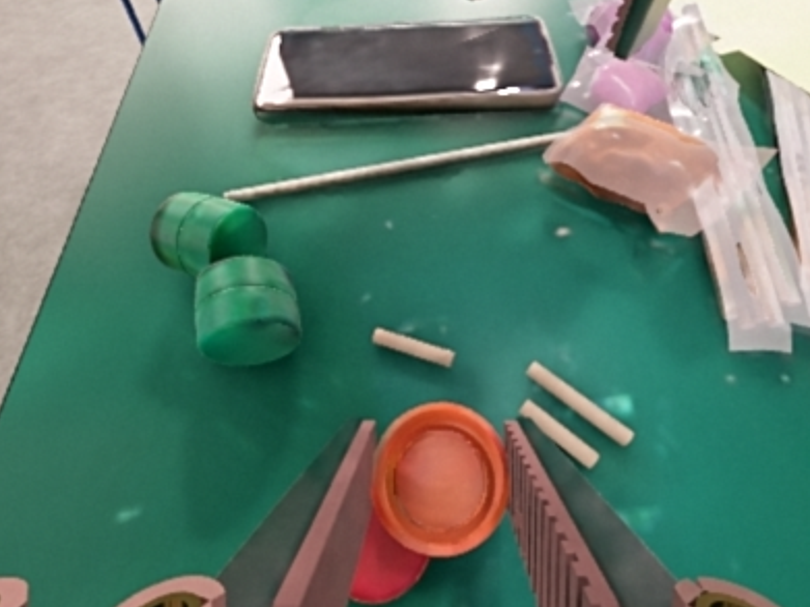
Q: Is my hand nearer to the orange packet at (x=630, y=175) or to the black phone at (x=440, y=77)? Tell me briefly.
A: That's the orange packet.
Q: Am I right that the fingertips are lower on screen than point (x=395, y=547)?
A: No.
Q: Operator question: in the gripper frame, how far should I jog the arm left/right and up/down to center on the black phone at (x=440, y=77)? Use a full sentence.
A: It's 0.1 inches right and 6.0 inches up in the gripper's frame.
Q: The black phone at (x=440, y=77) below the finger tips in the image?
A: No.
